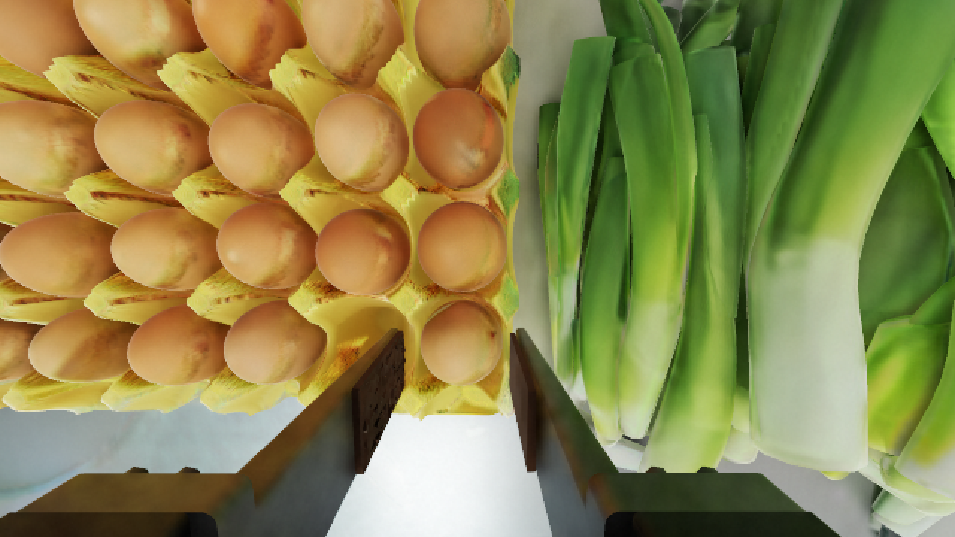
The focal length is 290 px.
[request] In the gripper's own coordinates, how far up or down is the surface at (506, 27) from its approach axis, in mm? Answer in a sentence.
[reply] The gripper's vertical error to the surface at (506, 27), expressed in its own frame, is 141 mm up.
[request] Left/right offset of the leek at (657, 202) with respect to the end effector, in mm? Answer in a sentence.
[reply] The lateral move that lines the hand up with the leek at (657, 202) is 93 mm right.
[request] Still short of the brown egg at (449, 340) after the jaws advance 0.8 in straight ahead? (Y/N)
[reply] N
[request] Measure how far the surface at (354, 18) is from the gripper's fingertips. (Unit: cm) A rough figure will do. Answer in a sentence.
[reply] The gap between the jaw tips and the surface at (354, 18) is about 15 cm.
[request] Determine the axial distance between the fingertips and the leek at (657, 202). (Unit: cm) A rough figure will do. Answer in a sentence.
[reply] In the pointing direction, the distance still to close between the jaws and the leek at (657, 202) is 2 cm.
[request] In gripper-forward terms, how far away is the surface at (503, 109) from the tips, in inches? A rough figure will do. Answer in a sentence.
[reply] The forward offset of the surface at (503, 109) from the gripper's fingertips along the gripper's axis is 1 in.
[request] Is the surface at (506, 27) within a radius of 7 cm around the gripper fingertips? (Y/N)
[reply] N
